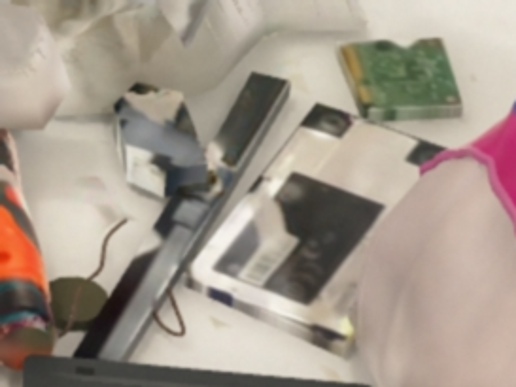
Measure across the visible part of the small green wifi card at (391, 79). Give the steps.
Actual size: about 2.7 cm
Endpoints: (346, 82), (455, 76)
Size in pixels = sqrt((455 - 346)^2 + (82 - 76)^2) = 109 px
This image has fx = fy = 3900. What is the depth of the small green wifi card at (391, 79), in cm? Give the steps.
Distance from the camera = focal length * actual size / size in pixels = 3900 * 2.7 / 109 = 96.6 cm
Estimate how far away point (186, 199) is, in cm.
89.9
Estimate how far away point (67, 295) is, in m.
0.871
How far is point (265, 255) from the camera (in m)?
0.891
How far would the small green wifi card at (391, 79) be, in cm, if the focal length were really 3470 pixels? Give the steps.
Distance from the camera = focal length * actual size / size in pixels = 3470 * 2.7 / 109 = 86.0 cm
